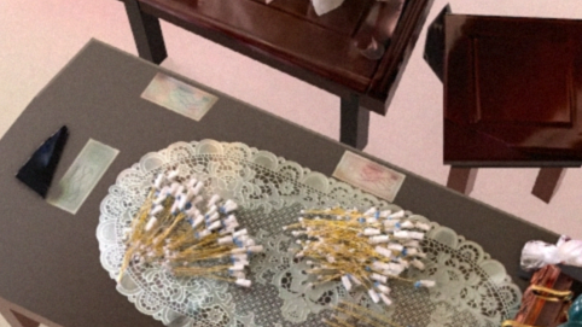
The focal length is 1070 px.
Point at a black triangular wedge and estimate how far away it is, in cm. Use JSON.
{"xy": [31, 175], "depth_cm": 207.6}
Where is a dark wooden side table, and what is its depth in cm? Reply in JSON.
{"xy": [534, 100], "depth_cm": 237.9}
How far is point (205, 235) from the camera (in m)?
2.046
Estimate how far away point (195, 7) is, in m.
2.411
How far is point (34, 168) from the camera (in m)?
2.082
